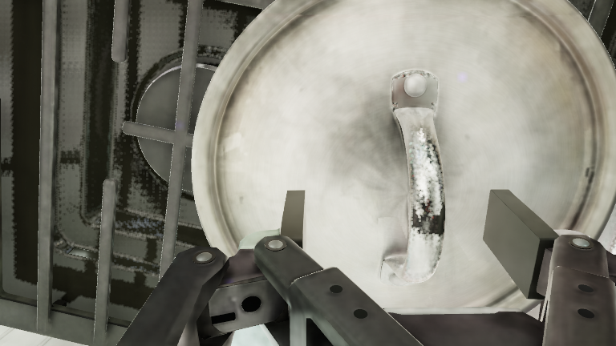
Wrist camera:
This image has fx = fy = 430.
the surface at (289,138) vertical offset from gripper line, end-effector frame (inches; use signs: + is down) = -0.7
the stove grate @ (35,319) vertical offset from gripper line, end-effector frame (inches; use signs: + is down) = +7.0
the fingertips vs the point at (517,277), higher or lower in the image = higher
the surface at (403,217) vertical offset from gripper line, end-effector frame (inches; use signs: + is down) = +0.6
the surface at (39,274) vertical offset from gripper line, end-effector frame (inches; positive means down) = +5.2
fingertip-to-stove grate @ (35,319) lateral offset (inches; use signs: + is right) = -10.6
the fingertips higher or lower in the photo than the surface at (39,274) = higher
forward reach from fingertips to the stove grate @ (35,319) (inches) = 5.7
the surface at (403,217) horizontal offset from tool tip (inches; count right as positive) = +0.4
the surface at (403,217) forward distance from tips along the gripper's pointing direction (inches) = 0.8
